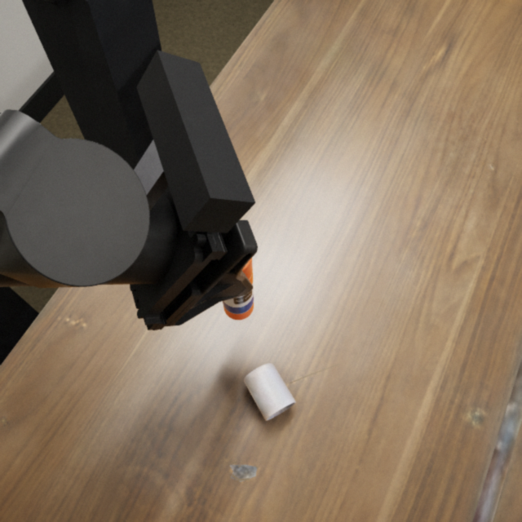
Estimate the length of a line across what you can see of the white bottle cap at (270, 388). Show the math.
Real size ≈ 3.3 cm
Edges: (253, 399), (283, 382)
Apparent size = √((283 − 253)² + (399 − 382)²) = 34 px
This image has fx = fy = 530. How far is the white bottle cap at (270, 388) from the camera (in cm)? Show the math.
Depth = focal length × real size ÷ apparent size = 530 × 3.3 ÷ 34 = 51.4 cm
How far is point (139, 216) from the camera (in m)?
0.218
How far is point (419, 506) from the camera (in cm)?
48.7
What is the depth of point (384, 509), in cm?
48.5
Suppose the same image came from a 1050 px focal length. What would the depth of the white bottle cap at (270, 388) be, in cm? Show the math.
Depth = focal length × real size ÷ apparent size = 1050 × 3.3 ÷ 34 = 101.9 cm
